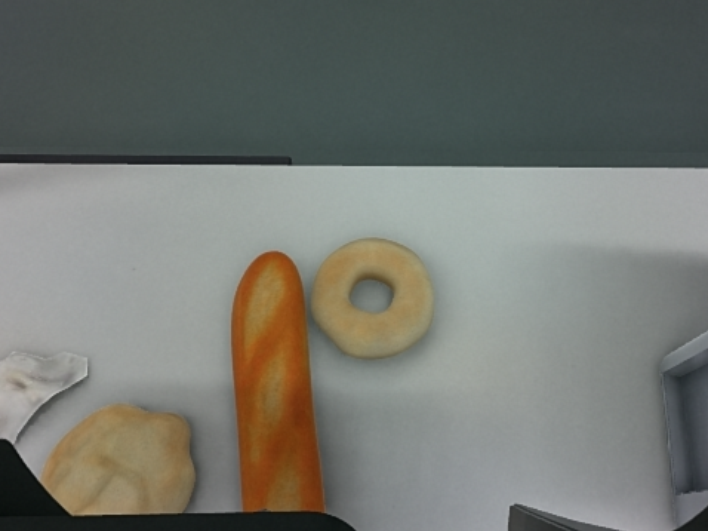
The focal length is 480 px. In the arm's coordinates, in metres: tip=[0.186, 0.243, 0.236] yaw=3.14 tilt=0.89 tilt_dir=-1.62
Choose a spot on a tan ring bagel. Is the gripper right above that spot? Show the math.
Tan ring bagel: pixel (365, 335)
Where the gripper would land: (375, 525)
Offset right in the picture ≈ -0.006 m
Offset up in the picture ≈ 0.135 m
Picture right, in the arm's axes = (cos(yaw), sin(yaw)) = (cos(3.14), sin(3.14)) = (-1.000, 0.002)
Picture up, in the arm's axes = (-sin(yaw), cos(yaw)) = (-0.002, -1.000)
Move = offset right * picture right + offset up * picture up = -0.006 * (-1.000, 0.002) + 0.135 * (-0.002, -1.000) = (0.006, -0.135) m
New position = tip + move = (0.186, 0.243) + (0.006, -0.135) = (0.192, 0.108) m
Distance to move = sqrt(0.006^2 + (-0.135)^2) = 0.135 m
Lined up (within 0.02 m)? 0.135 >= 0.02, so no
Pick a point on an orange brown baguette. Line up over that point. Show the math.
Orange brown baguette: pixel (255, 332)
Where the gripper would land: (375, 525)
Offset right in the picture ≈ -0.090 m
Offset up in the picture ≈ 0.135 m
Picture right, in the arm's axes = (cos(yaw), sin(yaw)) = (cos(3.14), sin(3.14)) = (-1.000, 0.002)
Picture up, in the arm's axes = (-sin(yaw), cos(yaw)) = (-0.002, -1.000)
Move = offset right * picture right + offset up * picture up = -0.090 * (-1.000, 0.002) + 0.135 * (-0.002, -1.000) = (0.090, -0.135) m
New position = tip + move = (0.186, 0.243) + (0.090, -0.135) = (0.276, 0.108) m
Distance to move = sqrt(0.090^2 + (-0.135)^2) = 0.162 m
Lined up before moving (within 0.02 m)? 0.162 >= 0.02, so no
